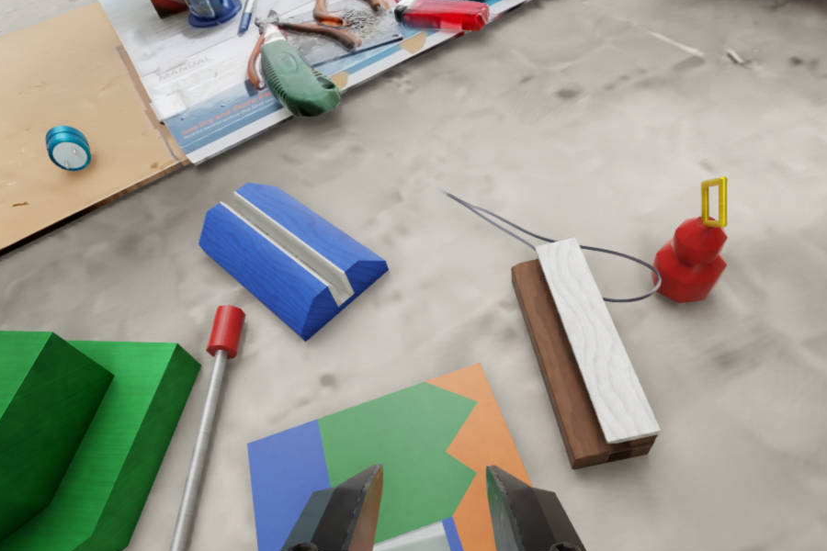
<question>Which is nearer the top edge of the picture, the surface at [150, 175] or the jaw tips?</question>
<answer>the surface at [150, 175]</answer>
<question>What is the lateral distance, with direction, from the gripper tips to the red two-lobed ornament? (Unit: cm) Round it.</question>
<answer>right by 11</answer>
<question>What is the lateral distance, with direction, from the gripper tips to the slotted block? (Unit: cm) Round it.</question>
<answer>left by 8</answer>
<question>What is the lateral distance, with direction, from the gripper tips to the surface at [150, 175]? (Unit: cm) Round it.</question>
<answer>left by 21</answer>
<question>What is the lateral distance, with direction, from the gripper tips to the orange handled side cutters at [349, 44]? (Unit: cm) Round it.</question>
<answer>left by 7</answer>
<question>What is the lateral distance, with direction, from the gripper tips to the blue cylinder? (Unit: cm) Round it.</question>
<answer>left by 28</answer>
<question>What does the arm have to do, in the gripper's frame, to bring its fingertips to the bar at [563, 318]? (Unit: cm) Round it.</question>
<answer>right by 6, up by 4, forward by 9</answer>
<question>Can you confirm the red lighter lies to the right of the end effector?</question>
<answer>yes</answer>
